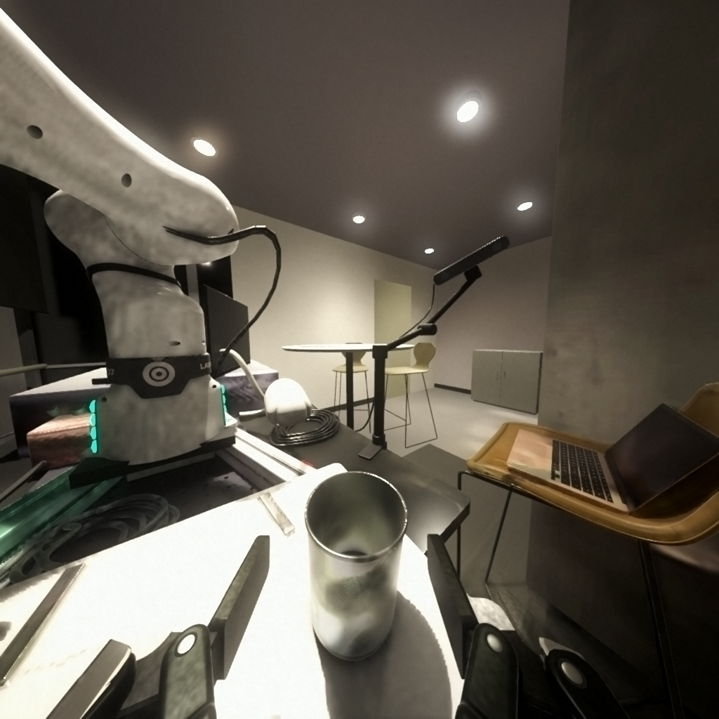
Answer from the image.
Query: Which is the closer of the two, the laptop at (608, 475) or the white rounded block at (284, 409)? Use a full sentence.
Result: Of the laptop at (608, 475) and the white rounded block at (284, 409), nearest the camera position is the white rounded block.
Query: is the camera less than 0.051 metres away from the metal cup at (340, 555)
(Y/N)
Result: N
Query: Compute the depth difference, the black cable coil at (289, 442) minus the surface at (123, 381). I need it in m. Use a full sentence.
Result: The difference in camera distance, the black cable coil at (289, 442) minus the surface at (123, 381), is 0.160 metres.
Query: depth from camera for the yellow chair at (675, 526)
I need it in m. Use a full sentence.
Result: Measured from the camera, the yellow chair at (675, 526) is 0.356 metres away.
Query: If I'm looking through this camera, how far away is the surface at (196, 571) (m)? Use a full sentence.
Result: The distance from the camera to the surface at (196, 571) is 0.153 metres.
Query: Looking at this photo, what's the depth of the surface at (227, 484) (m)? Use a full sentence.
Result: The distance from the camera to the surface at (227, 484) is 0.308 metres.
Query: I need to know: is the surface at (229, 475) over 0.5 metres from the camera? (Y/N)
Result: N
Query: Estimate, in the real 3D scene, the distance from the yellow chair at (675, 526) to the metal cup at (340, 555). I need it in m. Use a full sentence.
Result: The actual distance between the yellow chair at (675, 526) and the metal cup at (340, 555) is close to 0.636 metres.
